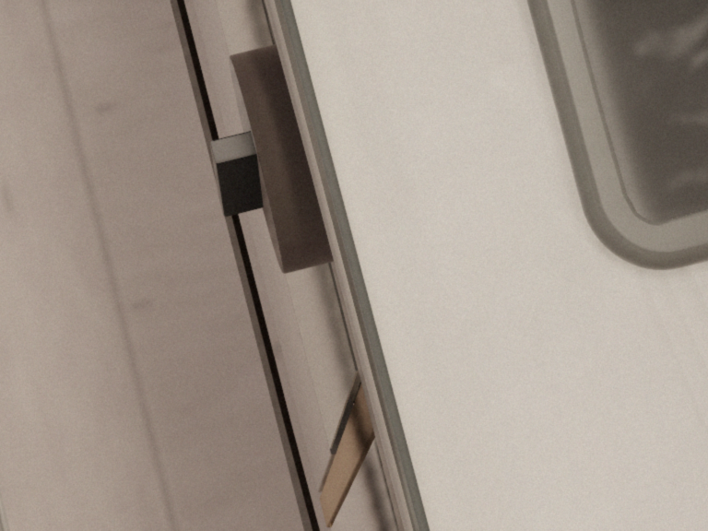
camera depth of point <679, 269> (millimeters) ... 615
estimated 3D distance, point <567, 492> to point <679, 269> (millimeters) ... 43
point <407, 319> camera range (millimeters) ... 613
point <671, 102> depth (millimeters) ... 615
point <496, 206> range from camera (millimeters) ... 616
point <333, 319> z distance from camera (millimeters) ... 759
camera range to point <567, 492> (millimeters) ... 610
